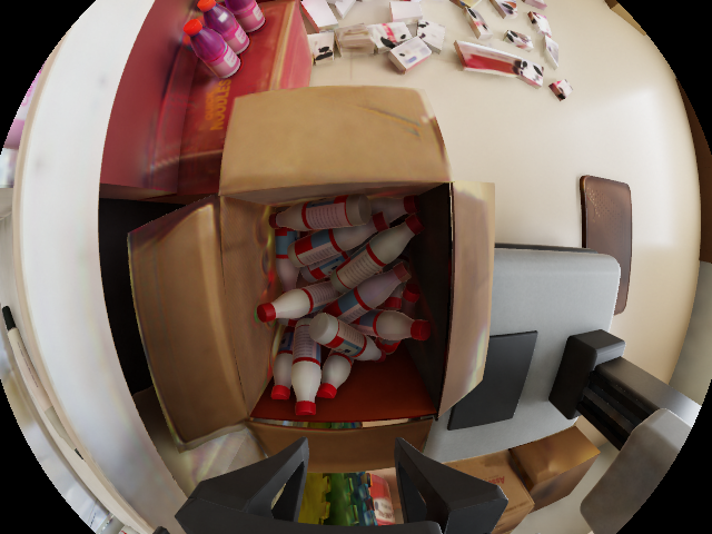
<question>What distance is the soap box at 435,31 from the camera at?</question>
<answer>43.7 centimetres.</answer>
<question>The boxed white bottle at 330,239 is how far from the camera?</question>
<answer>I'd say 33.7 centimetres.</answer>
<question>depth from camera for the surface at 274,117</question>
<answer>Depth: 22.0 centimetres.</answer>
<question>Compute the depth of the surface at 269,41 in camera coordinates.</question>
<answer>Close to 28.2 centimetres.</answer>
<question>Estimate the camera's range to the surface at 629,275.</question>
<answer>It's roughly 53.1 centimetres from the lens.</answer>
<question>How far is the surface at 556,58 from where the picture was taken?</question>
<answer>It's roughly 42.2 centimetres from the lens.</answer>
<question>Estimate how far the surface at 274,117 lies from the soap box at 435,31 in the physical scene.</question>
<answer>Around 57.4 centimetres.</answer>
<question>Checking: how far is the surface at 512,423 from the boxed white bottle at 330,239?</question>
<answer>approx 51.9 centimetres</answer>
